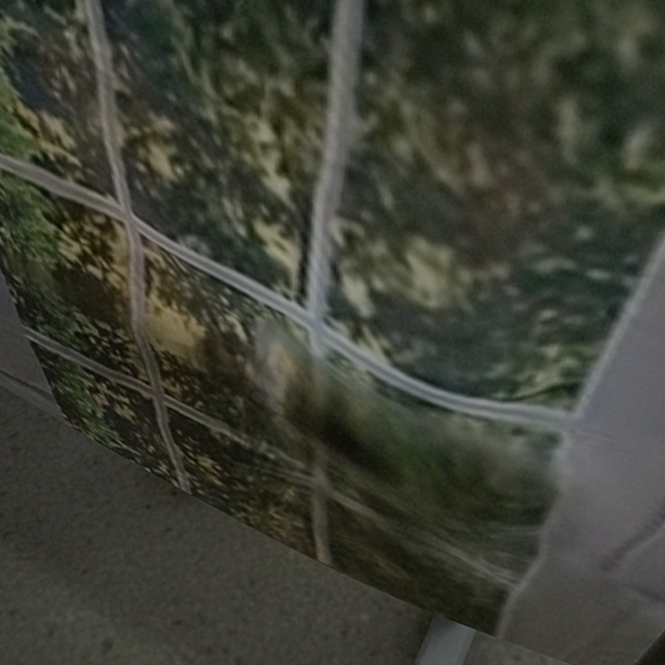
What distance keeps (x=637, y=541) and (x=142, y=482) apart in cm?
110.8

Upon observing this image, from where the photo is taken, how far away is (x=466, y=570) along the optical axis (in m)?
0.489

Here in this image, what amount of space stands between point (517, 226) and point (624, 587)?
0.852ft

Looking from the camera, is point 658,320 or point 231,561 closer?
point 658,320

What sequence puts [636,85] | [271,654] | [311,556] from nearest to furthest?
[636,85] < [311,556] < [271,654]

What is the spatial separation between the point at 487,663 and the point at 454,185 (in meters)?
1.063

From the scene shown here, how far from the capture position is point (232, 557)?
1.279 metres

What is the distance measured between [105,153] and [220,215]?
75 millimetres

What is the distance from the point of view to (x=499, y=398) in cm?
34.8

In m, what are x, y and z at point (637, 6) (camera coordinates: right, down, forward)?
(0.089, -0.095, 0.221)

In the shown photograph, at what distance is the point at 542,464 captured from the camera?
0.372 meters

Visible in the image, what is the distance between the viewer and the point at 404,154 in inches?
11.52

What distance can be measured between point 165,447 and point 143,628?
74.6 cm

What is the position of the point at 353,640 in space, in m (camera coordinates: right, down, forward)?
(0.032, 0.481, 1.189)

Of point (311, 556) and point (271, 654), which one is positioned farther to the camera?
point (271, 654)

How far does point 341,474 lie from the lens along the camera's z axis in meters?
0.471

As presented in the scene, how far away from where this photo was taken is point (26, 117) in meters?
0.420

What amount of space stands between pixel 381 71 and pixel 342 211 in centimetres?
6.6

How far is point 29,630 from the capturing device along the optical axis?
1198 millimetres

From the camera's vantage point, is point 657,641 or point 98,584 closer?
point 657,641

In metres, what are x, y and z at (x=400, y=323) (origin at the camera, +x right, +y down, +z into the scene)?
(0.030, -0.004, 0.340)

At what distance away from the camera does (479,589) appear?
50.1 cm

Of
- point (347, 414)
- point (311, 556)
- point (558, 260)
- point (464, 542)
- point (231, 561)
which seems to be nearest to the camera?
point (558, 260)
